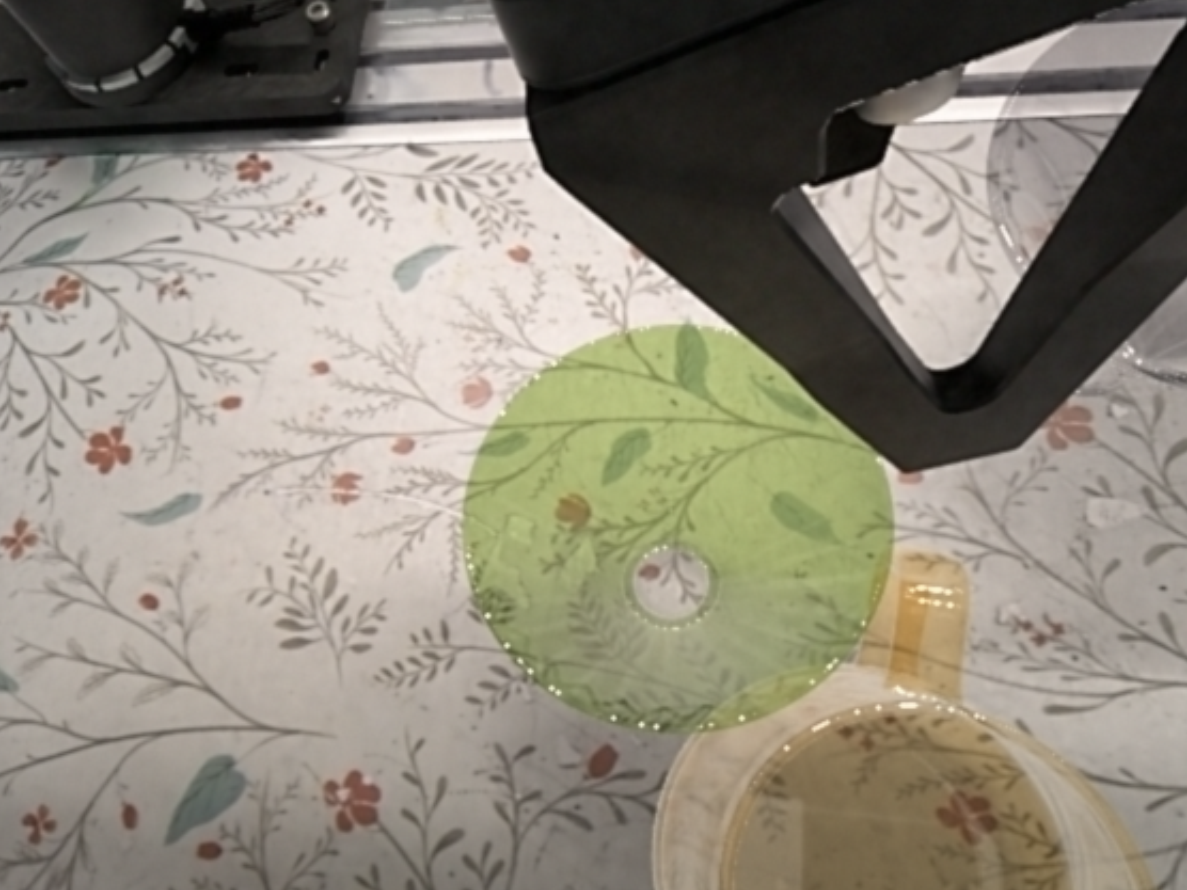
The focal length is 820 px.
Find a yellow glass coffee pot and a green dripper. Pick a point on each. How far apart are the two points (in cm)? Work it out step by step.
Yellow glass coffee pot: at (897, 861), depth ≈ 22.4 cm
Green dripper: at (780, 573), depth ≈ 21.0 cm
Difference in the image plane ≈ 8.8 cm
Depth difference = 22.4 − 21.0 = 1.4 cm
Distance = √(difference in the image plane² + depth difference²) = √(8.8² + 1.4²) = 8.9 cm
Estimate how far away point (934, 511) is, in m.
0.25
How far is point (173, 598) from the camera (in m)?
0.29
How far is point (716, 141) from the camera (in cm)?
5.5
